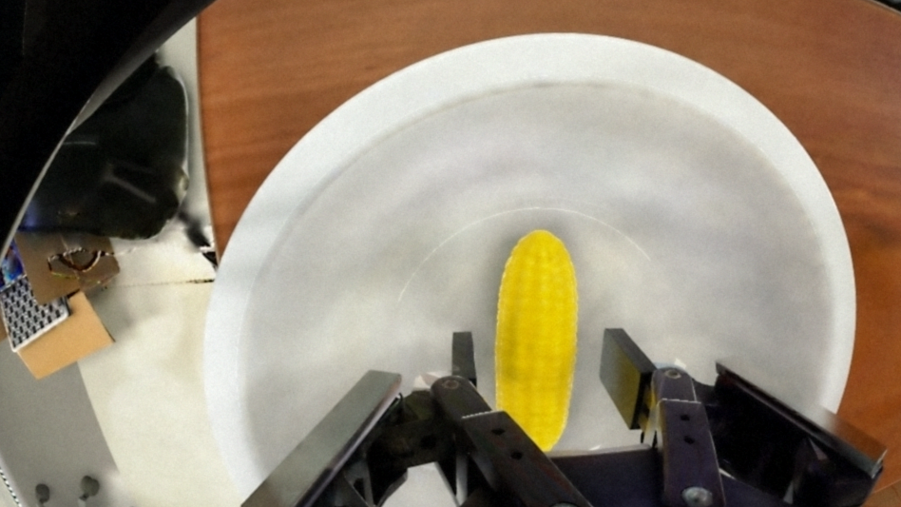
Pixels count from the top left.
In the eye-in-hand camera, the up/down gap between the gripper's aim and the spot at pixel 481,4 is 129 millimetres up.
In the eye-in-hand camera, the up/down gap between the gripper's aim and the spot at pixel 709,66 is 113 millimetres up.
To line up with the spot at pixel 481,4, the gripper must shift left.
Looking down the gripper's axis, the fingertips are behind the spot at pixel 481,4 by 18 millimetres.
The left/right gap between the gripper fingers and the spot at pixel 709,66 measures 73 millimetres right.
The forward offset of the spot at pixel 709,66 from the gripper's fingertips along the gripper's pointing direction is 19 millimetres.
